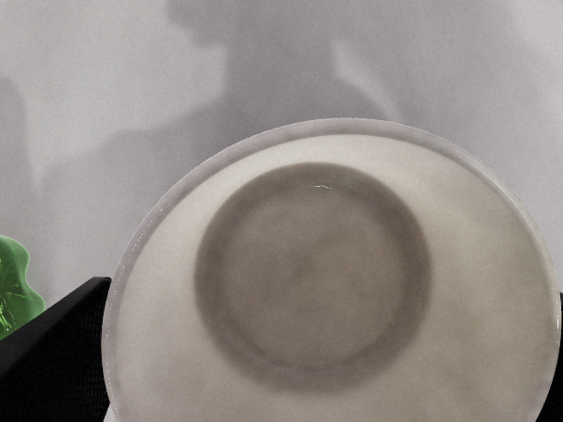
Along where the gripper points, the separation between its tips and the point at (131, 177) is six centimetres.
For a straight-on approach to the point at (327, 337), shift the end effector one centimetre right and four centimetres down.
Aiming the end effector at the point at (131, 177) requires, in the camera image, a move up.
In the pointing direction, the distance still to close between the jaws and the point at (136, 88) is eight centimetres.
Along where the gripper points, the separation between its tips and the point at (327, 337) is four centimetres.
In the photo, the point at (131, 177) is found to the left of the gripper.
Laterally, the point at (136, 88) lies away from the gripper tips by seven centimetres left.
